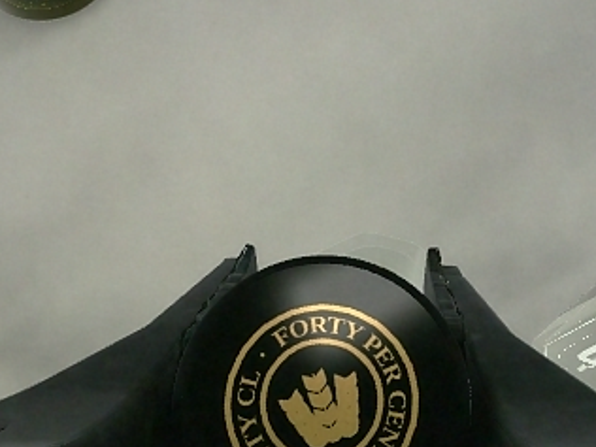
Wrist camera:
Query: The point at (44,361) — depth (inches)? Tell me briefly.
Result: From the viewpoint of this photo, the point at (44,361) is 16.7 in away.
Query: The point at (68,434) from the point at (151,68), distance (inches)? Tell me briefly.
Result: From the point at (68,434) to the point at (151,68) it is 16.0 in.
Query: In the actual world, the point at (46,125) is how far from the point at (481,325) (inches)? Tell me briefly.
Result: A string stretched from the point at (46,125) to the point at (481,325) would measure 15.1 in.
